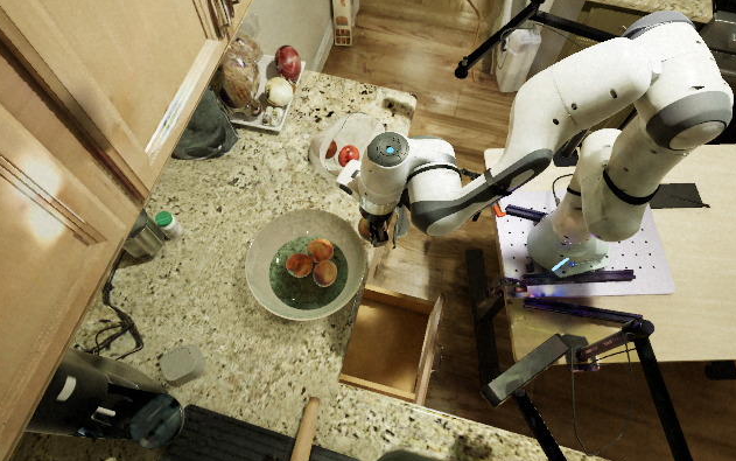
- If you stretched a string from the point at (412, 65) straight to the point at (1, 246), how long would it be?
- It's about 252.0 cm.
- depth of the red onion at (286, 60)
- That's 139.3 cm.
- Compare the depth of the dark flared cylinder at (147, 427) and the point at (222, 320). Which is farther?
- The point at (222, 320) is farther.
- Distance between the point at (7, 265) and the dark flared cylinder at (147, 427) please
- Looks like 58.4 cm.
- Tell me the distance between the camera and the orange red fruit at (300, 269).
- Looks like 116.4 cm.
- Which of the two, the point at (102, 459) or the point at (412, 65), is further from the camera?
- The point at (412, 65) is deeper.
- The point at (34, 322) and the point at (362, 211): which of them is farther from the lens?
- I'd go with the point at (362, 211).
